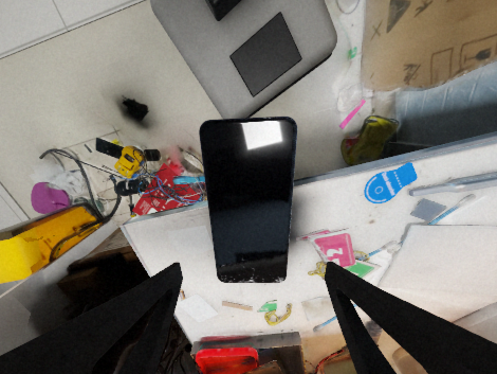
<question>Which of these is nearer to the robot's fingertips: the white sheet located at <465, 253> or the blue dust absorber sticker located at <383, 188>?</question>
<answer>the blue dust absorber sticker</answer>
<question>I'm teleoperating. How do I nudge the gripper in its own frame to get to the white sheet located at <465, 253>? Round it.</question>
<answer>right: 21 cm, then down: 3 cm, then forward: 7 cm</answer>
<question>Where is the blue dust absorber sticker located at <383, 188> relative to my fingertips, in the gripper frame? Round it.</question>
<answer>right: 12 cm, then up: 3 cm, then forward: 7 cm</answer>
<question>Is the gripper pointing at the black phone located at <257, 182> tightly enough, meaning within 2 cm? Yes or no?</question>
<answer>no</answer>
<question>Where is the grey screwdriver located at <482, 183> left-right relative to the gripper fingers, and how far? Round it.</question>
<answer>right: 18 cm</answer>
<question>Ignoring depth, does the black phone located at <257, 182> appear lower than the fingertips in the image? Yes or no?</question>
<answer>no</answer>
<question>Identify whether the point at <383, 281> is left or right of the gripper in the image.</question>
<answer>right</answer>
